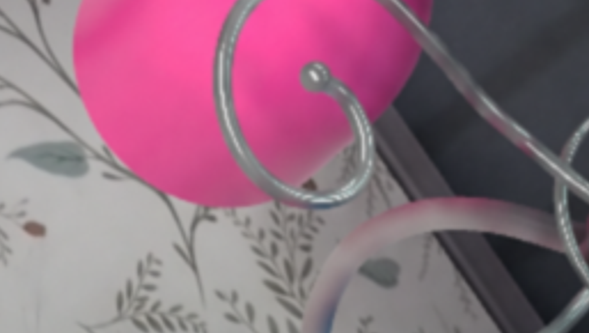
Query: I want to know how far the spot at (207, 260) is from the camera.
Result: 38.5 in
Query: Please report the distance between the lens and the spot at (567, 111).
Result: 41.1 in
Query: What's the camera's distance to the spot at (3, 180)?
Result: 37.2 in
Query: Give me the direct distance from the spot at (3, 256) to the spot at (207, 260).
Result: 3.3 in
